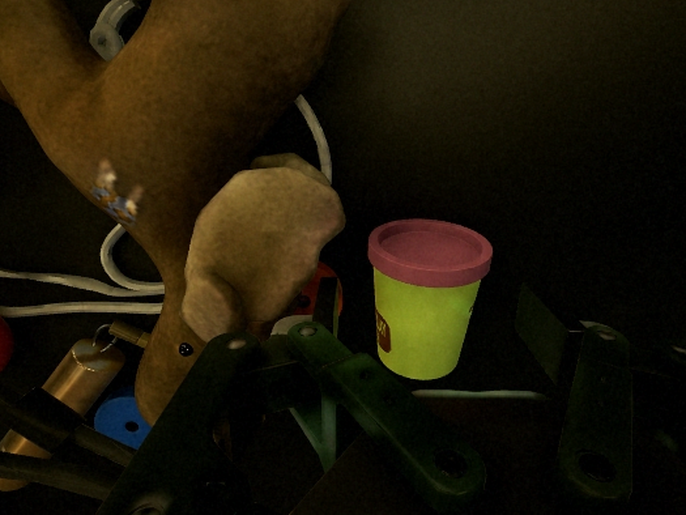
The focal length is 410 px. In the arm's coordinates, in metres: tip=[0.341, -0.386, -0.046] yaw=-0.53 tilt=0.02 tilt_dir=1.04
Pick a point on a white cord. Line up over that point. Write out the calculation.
White cord: pixel (64, 280)
Going straight down, the gripper lands at: (420, 272)
Gap right in the picture ≈ -0.161 m
Gap up in the picture ≈ -0.006 m
Picture right, in the arm's axes = (cos(yaw), sin(yaw)) = (cos(-0.53), sin(-0.53)) = (0.863, -0.506)
Picture up, in the arm's axes = (-sin(yaw), cos(yaw)) = (0.506, 0.863)
Move = gap right × picture right + gap up × picture up = -0.161 × (0.863, -0.506) + (-0.006) × (0.506, 0.863) = (-0.142, 0.076) m
Target = tip + move = (0.341, -0.386) + (-0.142, 0.076) = (0.199, -0.310) m
Length of the move = √((-0.142)² + 0.076²) = 0.161 m
Lined up already (within 0.02 m)? 0.161 ≥ 0.02, so no
